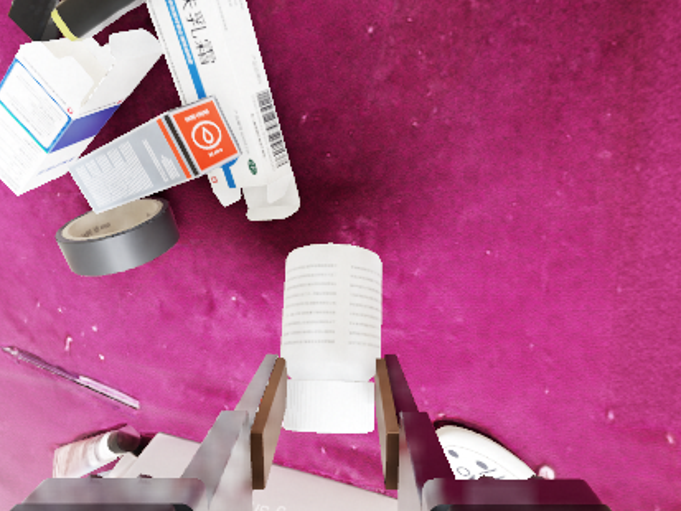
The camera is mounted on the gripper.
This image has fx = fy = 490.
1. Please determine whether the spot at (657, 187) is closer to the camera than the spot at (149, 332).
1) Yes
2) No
1
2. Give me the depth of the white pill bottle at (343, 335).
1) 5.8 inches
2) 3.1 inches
1
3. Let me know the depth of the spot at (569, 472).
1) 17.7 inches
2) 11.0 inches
2
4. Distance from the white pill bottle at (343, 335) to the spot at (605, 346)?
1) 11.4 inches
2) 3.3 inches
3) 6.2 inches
3
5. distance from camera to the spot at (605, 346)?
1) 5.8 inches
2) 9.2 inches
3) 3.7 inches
2
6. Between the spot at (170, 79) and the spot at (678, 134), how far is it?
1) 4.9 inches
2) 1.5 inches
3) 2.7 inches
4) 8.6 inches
4
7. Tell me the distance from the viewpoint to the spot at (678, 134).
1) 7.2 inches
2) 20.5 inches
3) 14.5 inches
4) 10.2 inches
1
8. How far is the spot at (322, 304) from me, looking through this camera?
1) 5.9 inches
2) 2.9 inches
1
